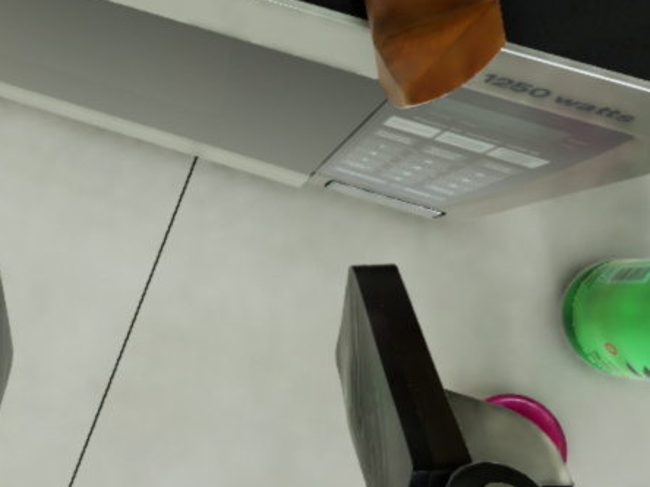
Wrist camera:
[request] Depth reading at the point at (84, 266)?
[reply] 0.479 metres
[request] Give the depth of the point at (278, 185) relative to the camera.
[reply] 0.502 metres
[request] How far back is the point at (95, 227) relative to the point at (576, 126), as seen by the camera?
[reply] 0.225 metres
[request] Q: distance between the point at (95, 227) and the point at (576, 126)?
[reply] 0.312 metres
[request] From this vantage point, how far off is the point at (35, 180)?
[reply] 0.477 metres
